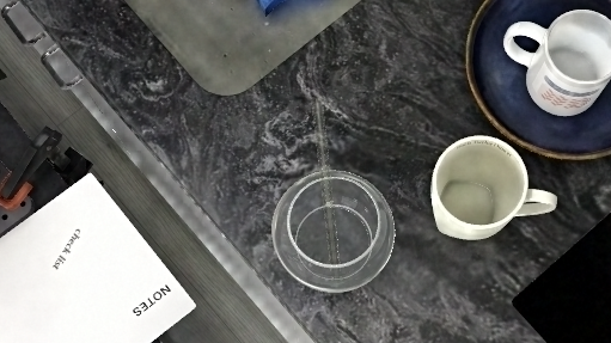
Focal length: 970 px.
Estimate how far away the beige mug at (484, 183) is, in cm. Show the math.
True size ≈ 9.7 cm
Endpoints: (432, 206), (524, 167)
Size in pixels = sqrt((524 - 432)^2 + (206 - 167)^2) = 100 px
Distance = focal length * true size / size in pixels = 970 * 9.7 / 100 = 94.1 cm
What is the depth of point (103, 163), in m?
1.936
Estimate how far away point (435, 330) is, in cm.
101.1
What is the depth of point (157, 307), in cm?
112.4
